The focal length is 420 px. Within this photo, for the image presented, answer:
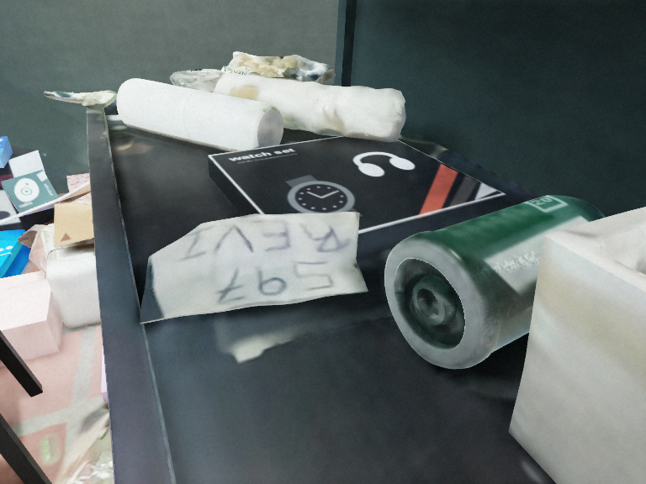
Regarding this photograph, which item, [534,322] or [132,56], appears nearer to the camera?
[534,322]

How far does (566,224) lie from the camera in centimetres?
25.0

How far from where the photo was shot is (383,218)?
35.7 cm

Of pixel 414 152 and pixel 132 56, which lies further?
pixel 132 56

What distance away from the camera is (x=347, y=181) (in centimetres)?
41.9

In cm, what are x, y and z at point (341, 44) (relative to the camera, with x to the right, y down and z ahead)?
(3.2, -35.6, 75.6)

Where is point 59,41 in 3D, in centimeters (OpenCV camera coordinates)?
(-98.6, -75.0, 157.5)

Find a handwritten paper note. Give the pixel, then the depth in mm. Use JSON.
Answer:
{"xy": [324, 245], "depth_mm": 308}

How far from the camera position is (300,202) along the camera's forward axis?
375mm

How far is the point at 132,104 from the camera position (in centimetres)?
55.2

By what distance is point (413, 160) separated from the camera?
0.476 metres

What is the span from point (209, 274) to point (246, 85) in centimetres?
35.9

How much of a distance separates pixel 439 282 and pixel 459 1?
44.7cm

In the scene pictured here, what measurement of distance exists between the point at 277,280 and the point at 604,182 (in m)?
0.343

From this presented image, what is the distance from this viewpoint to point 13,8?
4.834 feet

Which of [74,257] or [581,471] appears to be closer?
[581,471]

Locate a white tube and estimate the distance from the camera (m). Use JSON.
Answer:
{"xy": [162, 109], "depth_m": 0.533}

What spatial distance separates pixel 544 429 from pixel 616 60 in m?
0.351

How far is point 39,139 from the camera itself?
1.702 metres
